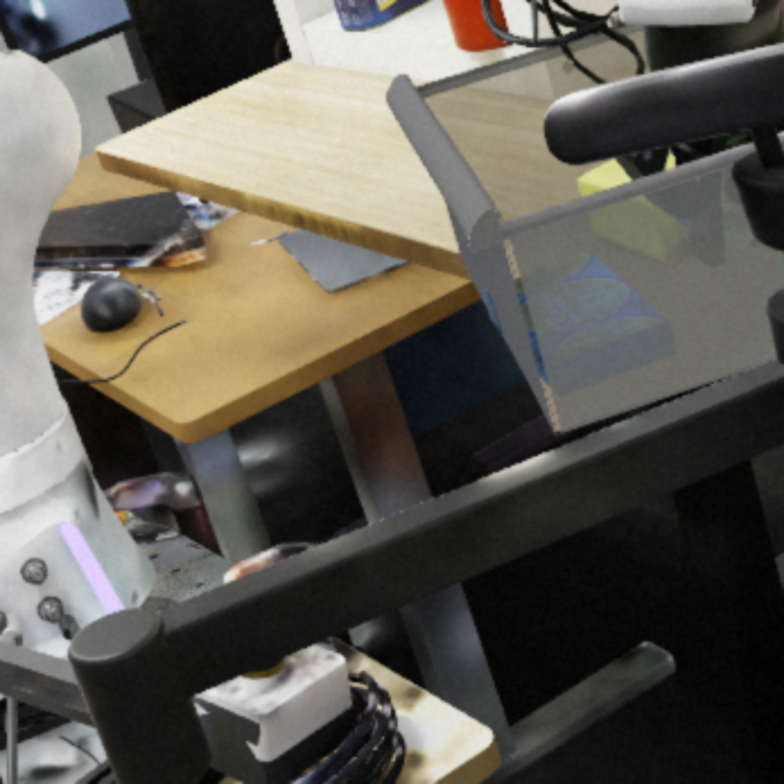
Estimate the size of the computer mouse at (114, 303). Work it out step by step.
Real span ≈ 6.8 cm
Edge pixels: (81, 303), (142, 303)
Span in the image = 142 - 81 = 61 px
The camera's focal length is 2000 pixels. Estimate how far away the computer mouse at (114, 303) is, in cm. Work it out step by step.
Distance from the camera = focal length × real span / span in the image = 2000 × 6.8 / 61 = 223.0 cm
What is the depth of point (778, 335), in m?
0.85
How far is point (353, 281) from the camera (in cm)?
216.3
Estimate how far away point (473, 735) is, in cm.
122.1
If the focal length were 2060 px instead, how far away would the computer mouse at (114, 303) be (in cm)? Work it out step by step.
Distance from the camera = focal length × real span / span in the image = 2060 × 6.8 / 61 = 229.6 cm
